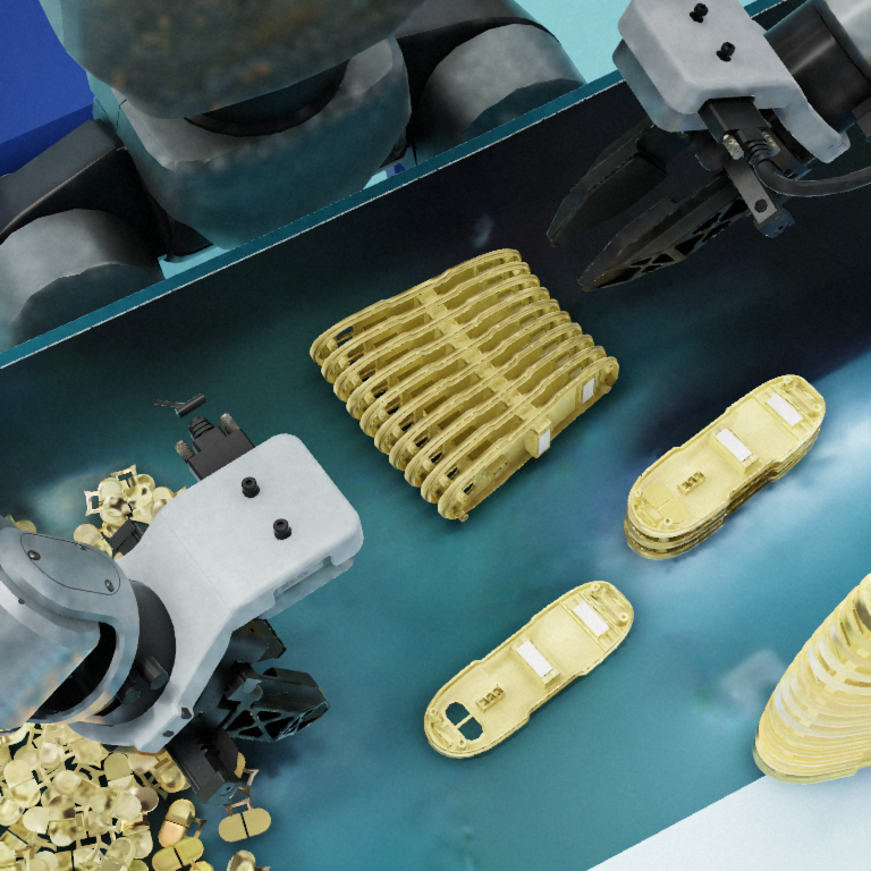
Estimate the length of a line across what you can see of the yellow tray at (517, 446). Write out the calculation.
True size ≈ 9.8 cm
Opposite edges: (441, 514), (616, 362)
Size in the image = √((616 − 441)² + (514 − 362)²) = 232 px
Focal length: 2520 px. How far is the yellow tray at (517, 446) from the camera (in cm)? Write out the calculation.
Depth = focal length × true size / size in the image = 2520 × 9.8 / 232 = 106.4 cm
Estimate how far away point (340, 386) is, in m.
1.041
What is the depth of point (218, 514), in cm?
84.3
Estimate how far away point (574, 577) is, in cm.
102.3
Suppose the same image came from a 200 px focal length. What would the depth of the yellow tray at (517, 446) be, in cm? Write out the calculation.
Depth = focal length × true size / size in the image = 200 × 9.8 / 232 = 8.4 cm
